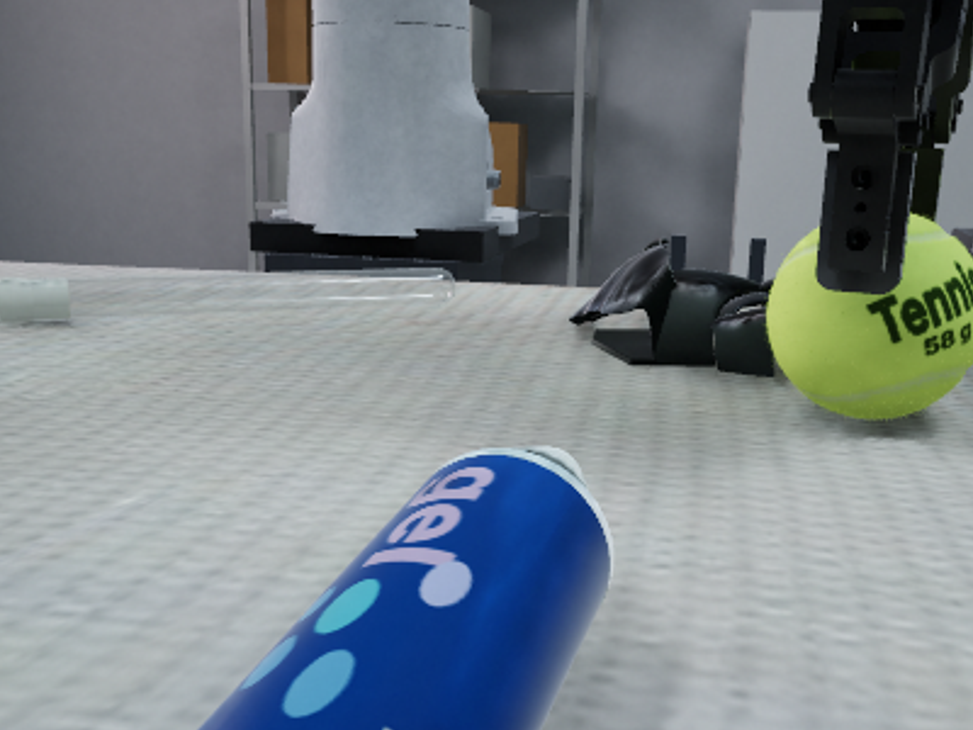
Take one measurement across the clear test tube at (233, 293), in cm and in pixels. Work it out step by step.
Real span ≈ 19.0 cm
Edges: (34, 299), (454, 288)
Span in the image = √((454 − 34)² + (299 − 288)²) = 420 px
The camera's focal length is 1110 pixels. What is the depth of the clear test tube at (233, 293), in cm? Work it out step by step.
Distance from the camera = focal length × real span ÷ span in the image = 1110 × 19.0 ÷ 420 = 50.2 cm
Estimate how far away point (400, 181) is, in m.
0.76
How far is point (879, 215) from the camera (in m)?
0.29
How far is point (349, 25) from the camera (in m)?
0.74
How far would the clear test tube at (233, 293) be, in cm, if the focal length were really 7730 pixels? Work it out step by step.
Distance from the camera = focal length × real span ÷ span in the image = 7730 × 19.0 ÷ 420 = 349.7 cm
